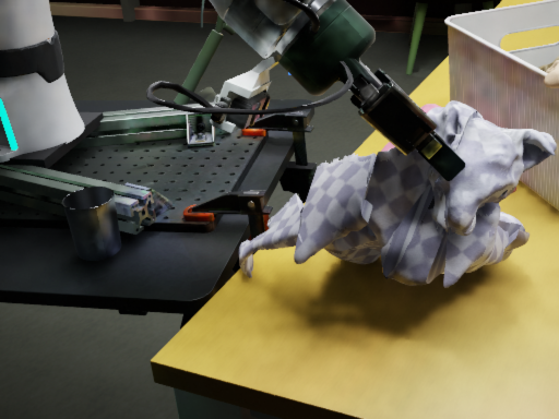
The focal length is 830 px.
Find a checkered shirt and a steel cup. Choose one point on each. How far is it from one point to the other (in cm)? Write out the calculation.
Checkered shirt: at (394, 188), depth ~ 75.7 cm
Steel cup: at (98, 243), depth ~ 94.7 cm
Difference in the image plane ~ 31.8 cm
Depth difference = 94.7 - 75.7 = 19.0 cm
Distance = sqrt(difference in the image plane**2 + depth difference**2) = sqrt(31.8**2 + 19.0**2) = 37.0 cm
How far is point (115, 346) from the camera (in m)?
2.05
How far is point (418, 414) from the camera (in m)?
0.69
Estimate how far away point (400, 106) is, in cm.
63.9
